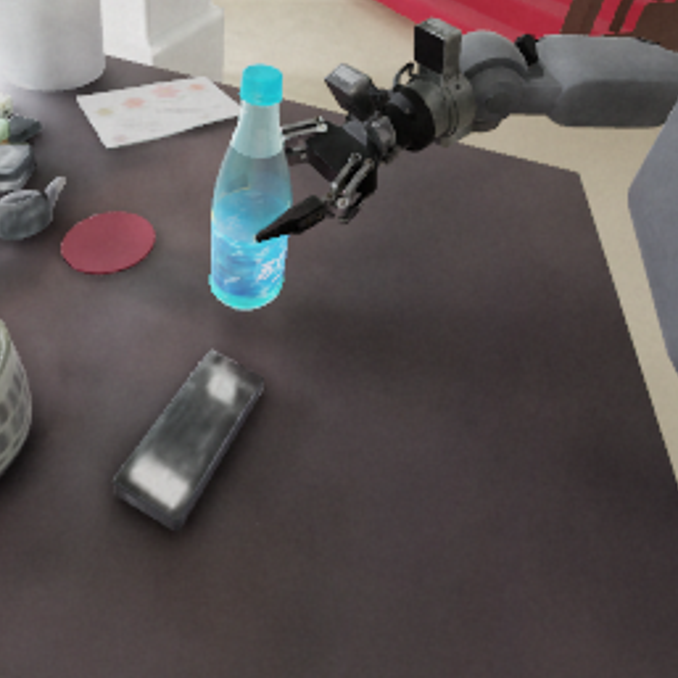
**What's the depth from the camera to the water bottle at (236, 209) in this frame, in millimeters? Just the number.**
388

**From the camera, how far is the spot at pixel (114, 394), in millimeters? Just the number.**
457

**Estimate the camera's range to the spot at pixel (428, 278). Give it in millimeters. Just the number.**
583

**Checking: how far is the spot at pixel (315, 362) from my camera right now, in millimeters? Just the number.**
502

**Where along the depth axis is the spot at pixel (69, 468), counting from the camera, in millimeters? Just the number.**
425

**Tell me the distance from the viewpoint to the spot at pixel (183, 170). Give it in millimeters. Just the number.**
623

